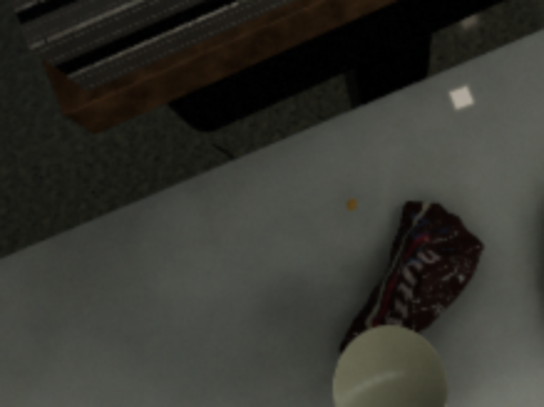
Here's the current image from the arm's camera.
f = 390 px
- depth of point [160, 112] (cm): 136.3
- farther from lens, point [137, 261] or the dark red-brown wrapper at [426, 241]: point [137, 261]
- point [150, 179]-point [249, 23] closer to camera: point [249, 23]
